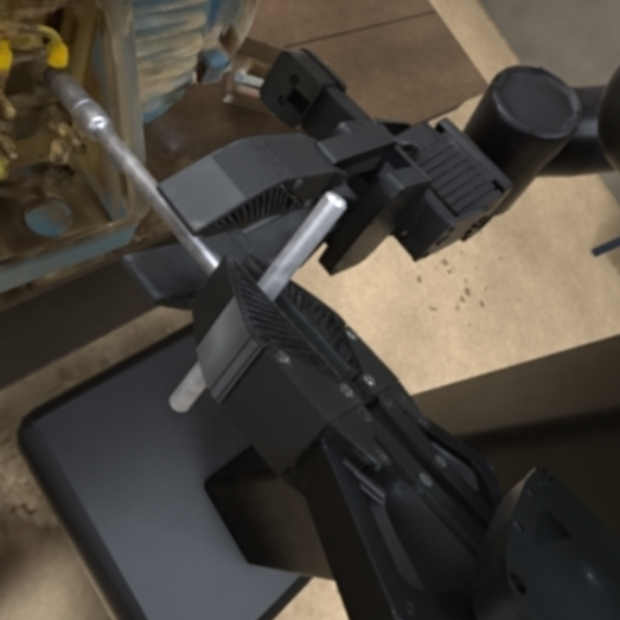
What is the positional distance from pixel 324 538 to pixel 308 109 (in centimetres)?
29.8

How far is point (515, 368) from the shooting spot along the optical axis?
1.749 ft

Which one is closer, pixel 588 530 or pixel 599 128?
pixel 588 530

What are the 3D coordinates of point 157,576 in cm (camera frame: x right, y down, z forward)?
(-25.6, 44.5, 98.7)

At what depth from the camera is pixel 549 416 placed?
1.265 feet

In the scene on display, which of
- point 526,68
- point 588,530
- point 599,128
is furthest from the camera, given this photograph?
point 526,68

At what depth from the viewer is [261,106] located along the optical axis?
0.577 meters

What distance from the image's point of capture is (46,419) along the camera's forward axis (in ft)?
3.203

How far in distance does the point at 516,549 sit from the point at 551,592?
1.2 centimetres

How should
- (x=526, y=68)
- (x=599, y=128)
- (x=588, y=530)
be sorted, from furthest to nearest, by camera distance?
(x=526, y=68) > (x=599, y=128) > (x=588, y=530)

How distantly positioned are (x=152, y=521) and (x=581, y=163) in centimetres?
90.5

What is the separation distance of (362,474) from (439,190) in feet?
0.890

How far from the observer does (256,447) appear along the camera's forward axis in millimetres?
175

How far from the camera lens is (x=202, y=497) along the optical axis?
41.55 inches

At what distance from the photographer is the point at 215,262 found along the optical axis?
210 millimetres

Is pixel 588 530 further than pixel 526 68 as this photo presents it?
No

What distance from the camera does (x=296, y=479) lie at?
0.171 meters

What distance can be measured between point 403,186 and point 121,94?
156mm

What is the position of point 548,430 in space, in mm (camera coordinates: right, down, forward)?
(166, 81, 379)

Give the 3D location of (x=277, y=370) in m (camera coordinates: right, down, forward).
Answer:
(-0.009, 0.017, 0.167)

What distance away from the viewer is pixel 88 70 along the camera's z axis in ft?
0.924

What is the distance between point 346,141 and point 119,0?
0.126 meters
